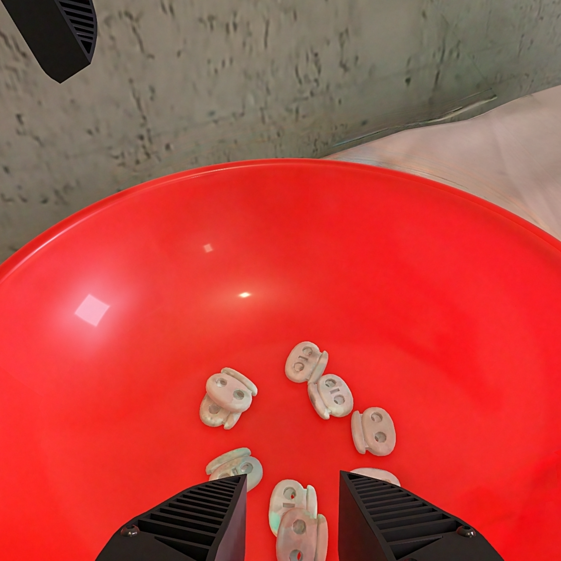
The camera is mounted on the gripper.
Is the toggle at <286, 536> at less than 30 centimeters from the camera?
yes
